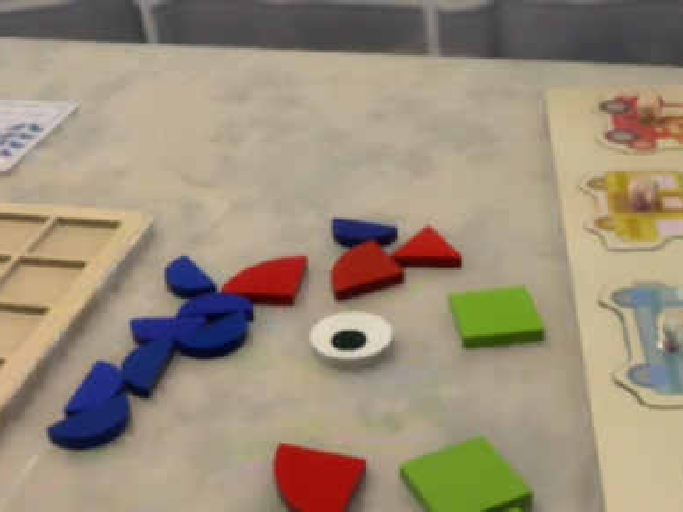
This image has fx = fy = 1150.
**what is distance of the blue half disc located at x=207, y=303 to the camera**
about 0.37 metres

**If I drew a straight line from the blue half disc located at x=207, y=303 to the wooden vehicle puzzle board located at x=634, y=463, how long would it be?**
about 0.15 metres

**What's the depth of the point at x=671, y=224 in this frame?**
about 0.39 metres

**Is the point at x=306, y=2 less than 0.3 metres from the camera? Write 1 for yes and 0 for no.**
0

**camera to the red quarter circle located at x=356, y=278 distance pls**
about 0.38 metres

